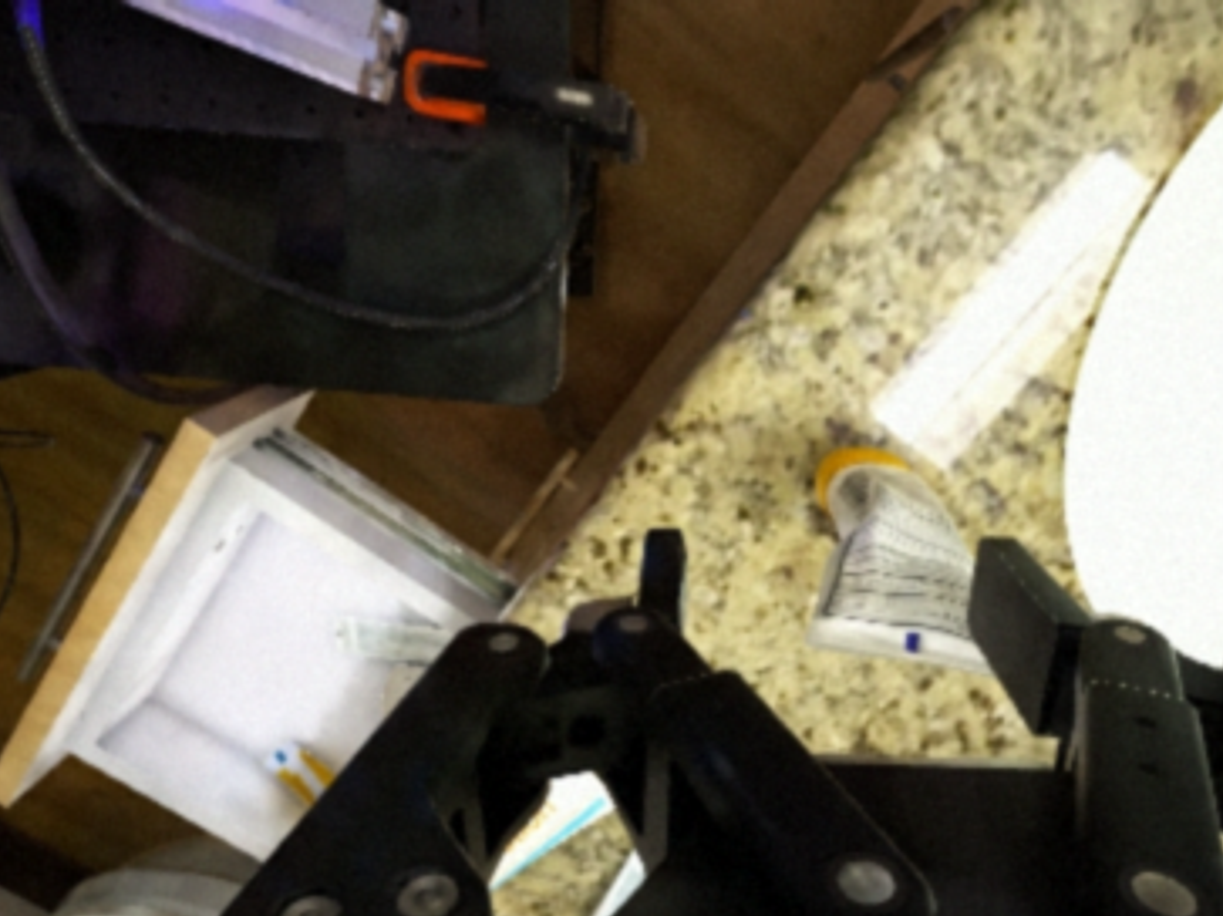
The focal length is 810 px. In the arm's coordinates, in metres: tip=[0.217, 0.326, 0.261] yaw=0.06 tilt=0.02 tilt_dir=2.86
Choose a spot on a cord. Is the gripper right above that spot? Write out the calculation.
Cord: pixel (42, 69)
Going straight down, the gripper lands at: (765, 374)
Error right in the image ≈ -0.314 m
Error up in the image ≈ 0.118 m
Image right, in the arm's axes = (cos(yaw), sin(yaw)) = (cos(0.06), sin(0.06)) = (0.998, 0.060)
Image up, in the arm's axes = (-sin(yaw), cos(yaw)) = (-0.060, 0.998)
Move = error right × image right + error up × image up = -0.314 × (0.998, 0.060) + 0.118 × (-0.060, 0.998) = (-0.320, 0.099) m
New position = tip + move = (0.217, 0.326) + (-0.320, 0.099) = (-0.103, 0.425) m
Distance to move = √((-0.320)² + 0.099²) = 0.335 m
Lined up (within 0.02 m)? 0.335 ≥ 0.02, so no
